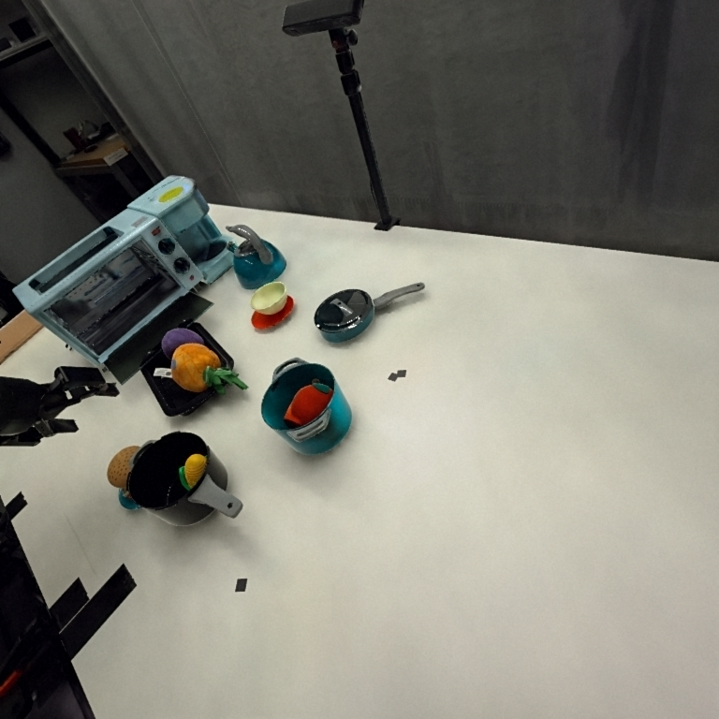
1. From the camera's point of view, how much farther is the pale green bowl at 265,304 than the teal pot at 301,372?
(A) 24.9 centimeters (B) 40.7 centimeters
(A) 24.9 centimeters
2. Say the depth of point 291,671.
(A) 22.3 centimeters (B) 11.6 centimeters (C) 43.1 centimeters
(C) 43.1 centimeters
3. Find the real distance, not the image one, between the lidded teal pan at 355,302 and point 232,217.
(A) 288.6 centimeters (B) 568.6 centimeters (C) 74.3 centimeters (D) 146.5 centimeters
(C) 74.3 centimeters
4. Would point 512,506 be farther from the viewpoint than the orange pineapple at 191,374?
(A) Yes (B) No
(B) No
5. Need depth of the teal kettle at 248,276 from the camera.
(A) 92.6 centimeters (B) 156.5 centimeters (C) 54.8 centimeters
(A) 92.6 centimeters
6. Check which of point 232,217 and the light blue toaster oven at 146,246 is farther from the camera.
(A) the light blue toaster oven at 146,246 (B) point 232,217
(B) point 232,217
